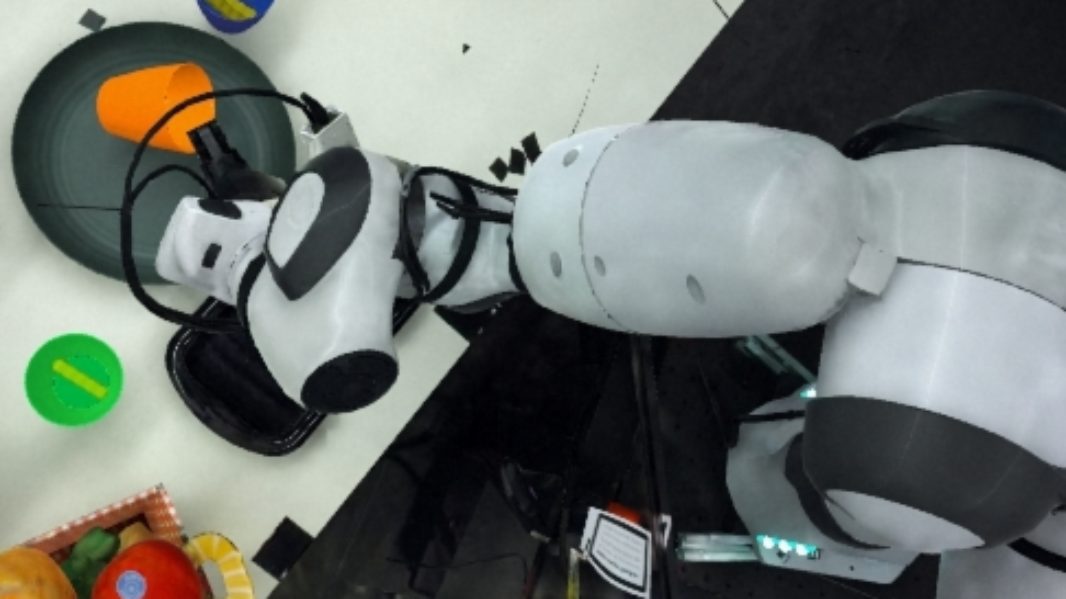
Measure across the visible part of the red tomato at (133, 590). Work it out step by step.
Real size ~ 8.3 cm
Opposite edges: (92, 590), (201, 590)
Size in pixels = 201 - 92 = 109 px
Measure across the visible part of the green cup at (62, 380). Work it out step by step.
Real size ~ 8.1 cm
Opposite edges: (24, 380), (122, 380)
Size in pixels = 122 - 24 = 98 px
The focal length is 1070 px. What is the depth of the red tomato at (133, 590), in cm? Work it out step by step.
Distance = focal length * real size / size in pixels = 1070 * 8.3 / 109 = 81.5 cm
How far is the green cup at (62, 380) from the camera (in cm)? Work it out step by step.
Distance = focal length * real size / size in pixels = 1070 * 8.1 / 98 = 88.4 cm
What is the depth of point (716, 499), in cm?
106.7
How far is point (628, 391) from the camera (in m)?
1.073
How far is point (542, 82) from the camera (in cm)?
113.7
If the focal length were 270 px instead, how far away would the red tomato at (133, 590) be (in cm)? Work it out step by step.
Distance = focal length * real size / size in pixels = 270 * 8.3 / 109 = 20.6 cm
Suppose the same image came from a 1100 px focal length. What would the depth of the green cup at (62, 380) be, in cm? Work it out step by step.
Distance = focal length * real size / size in pixels = 1100 * 8.1 / 98 = 90.9 cm
